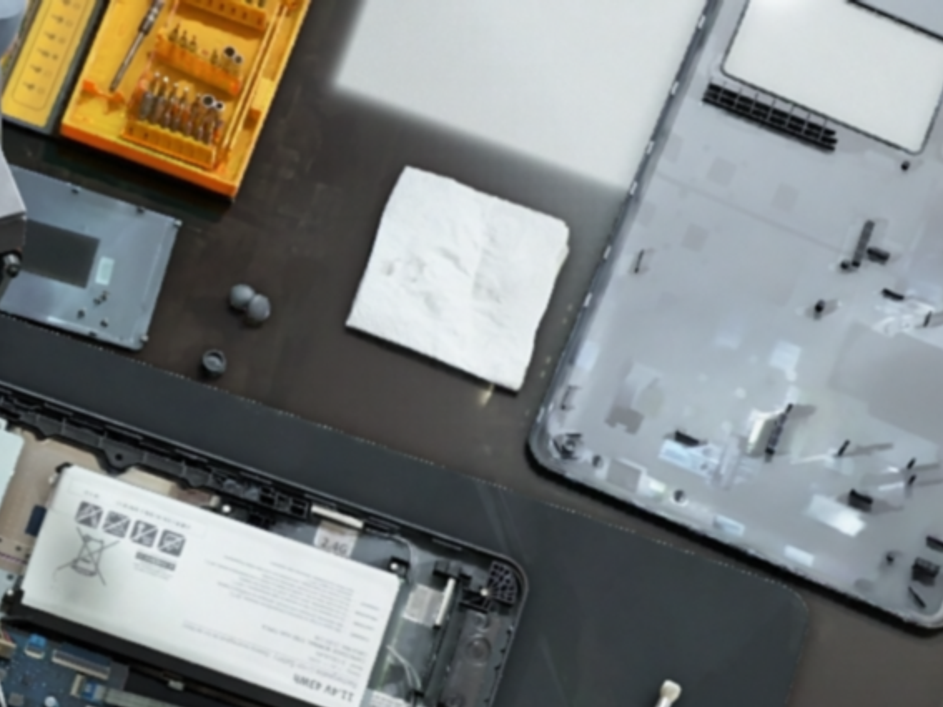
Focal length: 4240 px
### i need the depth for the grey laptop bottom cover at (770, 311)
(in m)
2.30 meters

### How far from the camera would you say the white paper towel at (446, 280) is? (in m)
2.28 meters

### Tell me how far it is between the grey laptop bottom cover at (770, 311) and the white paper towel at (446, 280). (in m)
0.18 meters

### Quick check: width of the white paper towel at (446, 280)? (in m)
0.10 meters

